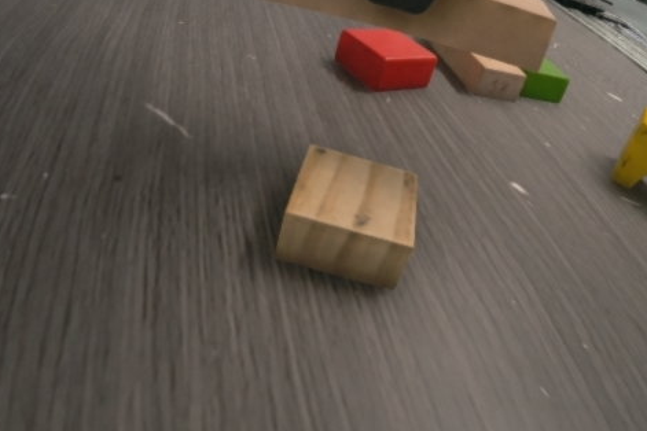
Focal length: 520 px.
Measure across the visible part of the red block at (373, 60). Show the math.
Actual size ≈ 4.3 cm
Opposite edges: (335, 60), (436, 60)
Size in the image = 436 − 335 = 101 px
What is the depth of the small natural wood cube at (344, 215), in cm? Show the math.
Actual size ≈ 2.8 cm
Opposite edges: (289, 200), (414, 235)
Size in the image = √((414 − 289)² + (235 − 200)²) = 130 px
Distance from the camera = focal length × actual size / size in the image = 520 × 2.8 / 130 = 11.2 cm
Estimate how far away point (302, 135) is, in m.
0.163
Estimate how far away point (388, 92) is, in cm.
20.5
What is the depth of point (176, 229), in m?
0.116
